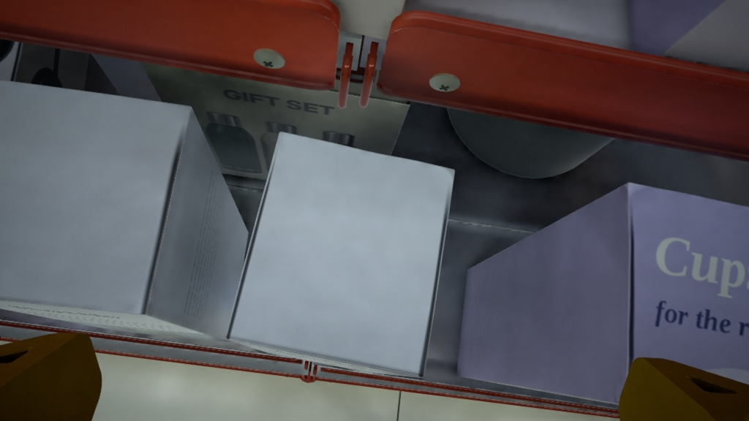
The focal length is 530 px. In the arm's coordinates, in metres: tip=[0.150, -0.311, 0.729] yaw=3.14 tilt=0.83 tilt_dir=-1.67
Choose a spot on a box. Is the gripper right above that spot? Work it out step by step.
Box: at (383, 219)
Where the gripper would land: (316, 366)
Error right in the image ≈ 0.020 m
Error up in the image ≈ 0.066 m
Image right, in the arm's axes = (cos(yaw), sin(yaw)) = (cos(3.14), sin(3.14)) = (-1.000, 0.002)
Image up, in the arm's axes = (-sin(yaw), cos(yaw)) = (-0.002, -1.000)
Move = error right × image right + error up × image up = 0.020 × (-1.000, 0.002) + 0.066 × (-0.002, -1.000) = (-0.020, -0.066) m
New position = tip + move = (0.150, -0.311) + (-0.020, -0.066) = (0.130, -0.377) m
Distance to move = √((-0.020)² + (-0.066)²) = 0.069 m
Lined up (within 0.02 m)? 0.069 ≥ 0.02, so no
